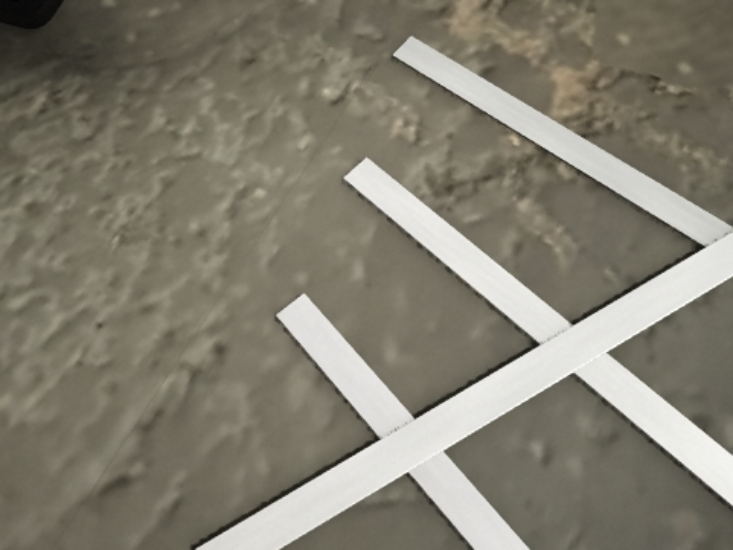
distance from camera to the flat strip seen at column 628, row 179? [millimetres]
About 321 millimeters.

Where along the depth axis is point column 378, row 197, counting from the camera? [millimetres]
The camera is 321 millimeters from point column 378, row 197.

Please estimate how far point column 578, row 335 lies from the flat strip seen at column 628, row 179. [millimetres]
74 millimeters or so.

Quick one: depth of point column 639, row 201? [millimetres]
Somewhere near 317 millimeters.

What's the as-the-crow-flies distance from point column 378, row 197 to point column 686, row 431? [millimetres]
Estimated: 143 millimeters.

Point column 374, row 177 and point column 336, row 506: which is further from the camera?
Point column 374, row 177 is further.

